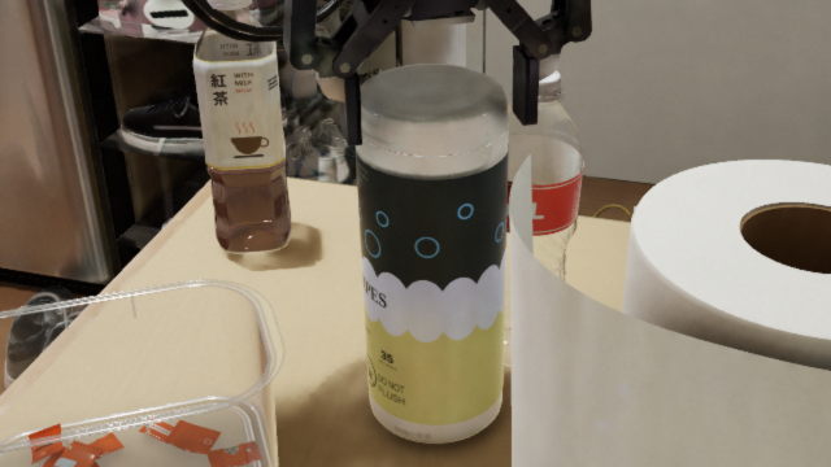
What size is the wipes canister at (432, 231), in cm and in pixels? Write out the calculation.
Real span ≈ 22.6 cm
Opposite edges: (432, 63), (432, 443)
Apparent span = 443 - 63 = 380 px
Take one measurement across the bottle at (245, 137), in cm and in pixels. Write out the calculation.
Real span ≈ 5.9 cm
Opposite edges: (204, 142), (284, 134)
Apparent span = sqrt((284 - 204)^2 + (142 - 134)^2) = 80 px
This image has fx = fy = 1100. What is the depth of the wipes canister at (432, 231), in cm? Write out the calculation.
Depth = focal length * real span / apparent span = 1100 * 22.6 / 380 = 65.4 cm
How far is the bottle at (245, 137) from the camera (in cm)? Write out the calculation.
Depth = focal length * real span / apparent span = 1100 * 5.9 / 80 = 81.1 cm
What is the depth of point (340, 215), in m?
0.91
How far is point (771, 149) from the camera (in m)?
2.41
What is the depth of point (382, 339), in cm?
64.1
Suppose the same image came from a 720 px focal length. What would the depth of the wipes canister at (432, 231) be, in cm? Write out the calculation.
Depth = focal length * real span / apparent span = 720 * 22.6 / 380 = 42.8 cm
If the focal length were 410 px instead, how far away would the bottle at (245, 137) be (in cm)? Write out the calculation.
Depth = focal length * real span / apparent span = 410 * 5.9 / 80 = 30.2 cm
